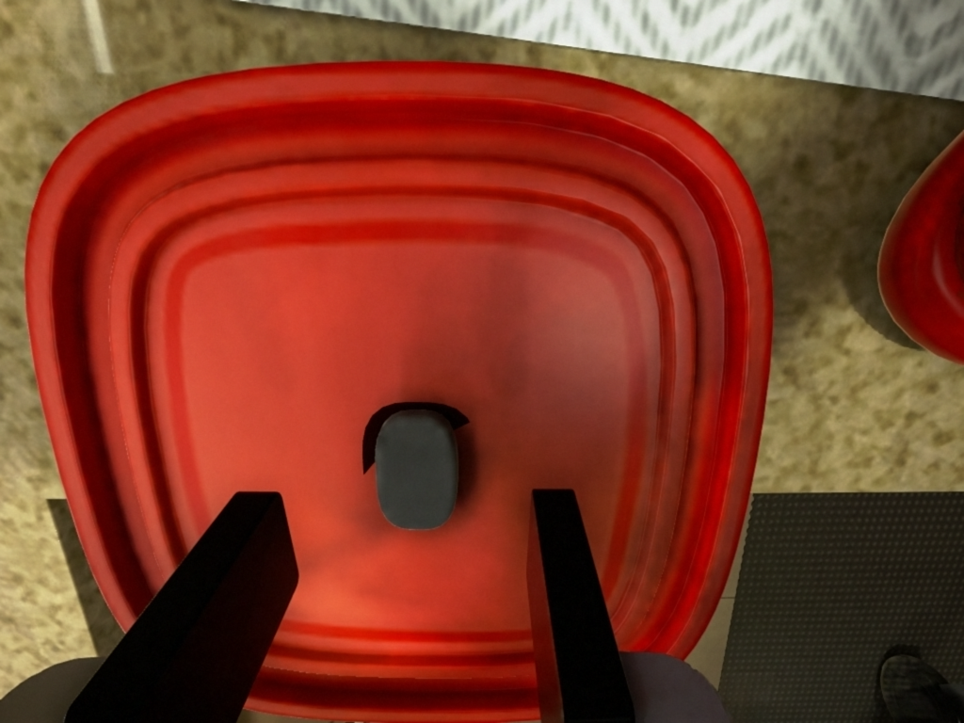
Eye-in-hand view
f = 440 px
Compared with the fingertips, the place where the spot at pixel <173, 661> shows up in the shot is lower.
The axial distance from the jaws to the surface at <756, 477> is 0.08 metres.
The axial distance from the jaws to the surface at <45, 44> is 0.09 metres.
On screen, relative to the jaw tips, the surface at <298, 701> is lower.
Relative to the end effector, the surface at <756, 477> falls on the right.
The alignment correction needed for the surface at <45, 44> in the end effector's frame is 0.11 metres left and 0.10 metres up.
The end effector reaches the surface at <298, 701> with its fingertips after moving 0.04 metres left, 0.07 metres down and 0.01 metres forward.
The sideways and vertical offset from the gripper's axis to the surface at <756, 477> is 0.12 metres right and 0.04 metres down.
